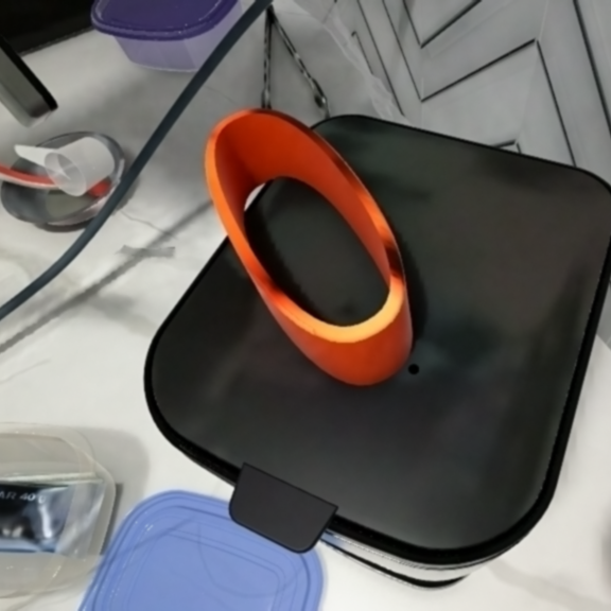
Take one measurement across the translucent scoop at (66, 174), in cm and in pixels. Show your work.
Real size ≈ 5.2 cm
Edges: (63, 146), (68, 193)
Apparent size = √((68 - 63)² + (193 - 146)²) = 47 px
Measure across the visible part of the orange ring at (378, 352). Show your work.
Real size ≈ 4.4 cm
Edges: (252, 278), (378, 207)
Apparent size = √((378 - 252)² + (278 - 207)²) = 145 px
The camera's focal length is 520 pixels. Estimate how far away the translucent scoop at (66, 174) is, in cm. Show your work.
Depth = focal length × real size / apparent size = 520 × 5.2 / 47 = 57.5 cm
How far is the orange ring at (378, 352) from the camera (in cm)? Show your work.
Depth = focal length × real size / apparent size = 520 × 4.4 / 145 = 15.8 cm
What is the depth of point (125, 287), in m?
0.506
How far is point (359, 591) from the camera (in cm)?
36.0
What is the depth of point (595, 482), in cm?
38.4
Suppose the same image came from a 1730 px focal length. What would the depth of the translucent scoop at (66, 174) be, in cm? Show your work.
Depth = focal length × real size / apparent size = 1730 × 5.2 / 47 = 191.4 cm
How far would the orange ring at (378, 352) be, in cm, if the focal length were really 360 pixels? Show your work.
Depth = focal length × real size / apparent size = 360 × 4.4 / 145 = 10.9 cm
